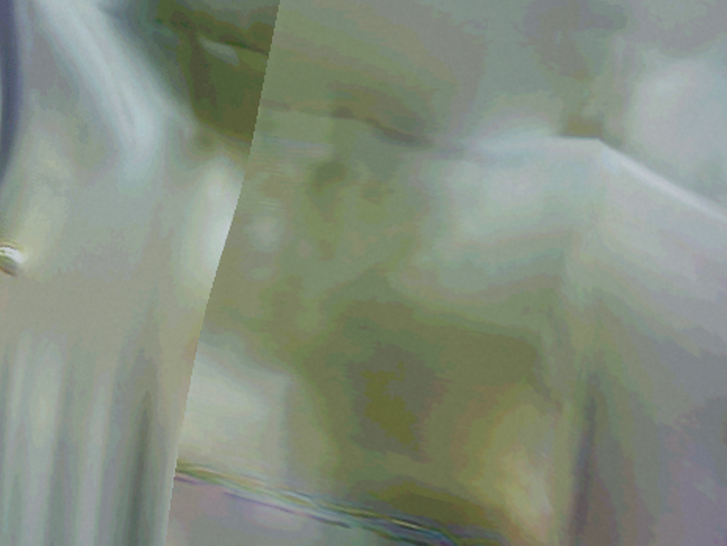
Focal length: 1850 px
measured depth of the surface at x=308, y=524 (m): 1.65
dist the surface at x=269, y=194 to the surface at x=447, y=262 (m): 0.17
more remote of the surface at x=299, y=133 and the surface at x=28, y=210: surface at x=28, y=210
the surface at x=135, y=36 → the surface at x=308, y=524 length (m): 0.60
